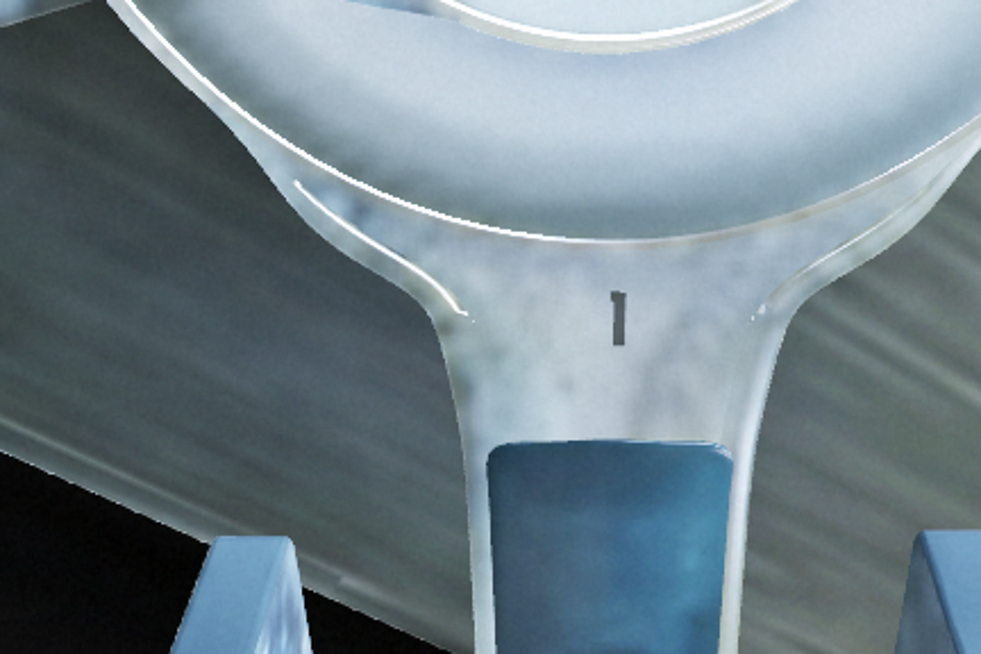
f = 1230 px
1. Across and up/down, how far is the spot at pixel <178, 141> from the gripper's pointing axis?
0.050 meters to the left, 0.029 meters up
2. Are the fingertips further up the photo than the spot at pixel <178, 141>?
no
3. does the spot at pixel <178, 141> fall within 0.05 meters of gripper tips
no
